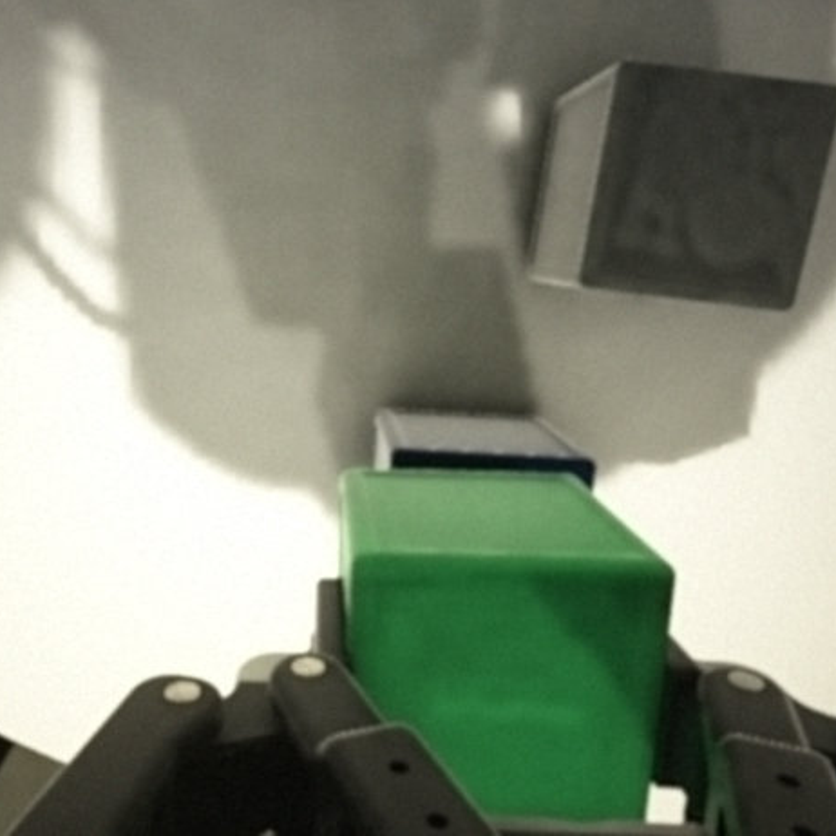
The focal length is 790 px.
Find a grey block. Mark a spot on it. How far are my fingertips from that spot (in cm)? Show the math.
Where the fingertips would meet: at (463, 614), depth ≈ 16.7 cm
Grey block: at (715, 192), depth ≈ 18.5 cm
Ahead = object depth - fingertip depth = 18.5 - 16.7 = 1.8 cm
Right of the fingertips ≈ 6.3 cm
Down from the fingertips ≈ -9.4 cm
Distance = √(ahead² + right² + down²) = √(1.8² + 6.3² + (-9.4)²) = 11.5 cm
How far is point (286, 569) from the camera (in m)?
0.260
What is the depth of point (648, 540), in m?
0.256
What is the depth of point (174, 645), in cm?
26.6
